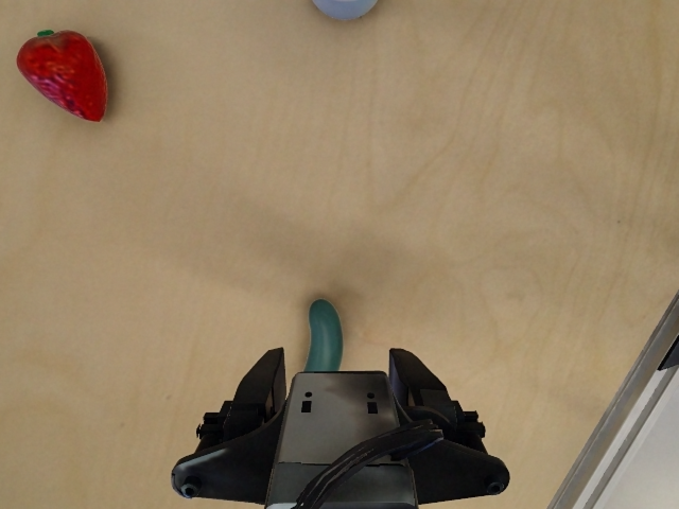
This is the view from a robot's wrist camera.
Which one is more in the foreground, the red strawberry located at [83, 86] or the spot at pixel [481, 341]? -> the red strawberry located at [83, 86]
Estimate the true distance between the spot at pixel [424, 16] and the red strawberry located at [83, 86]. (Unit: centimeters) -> 20.0cm
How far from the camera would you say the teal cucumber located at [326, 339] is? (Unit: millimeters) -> 248mm
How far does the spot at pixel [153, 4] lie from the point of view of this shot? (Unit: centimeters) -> 24.2cm
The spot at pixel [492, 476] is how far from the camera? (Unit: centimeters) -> 12.0cm
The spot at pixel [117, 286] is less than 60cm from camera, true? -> yep
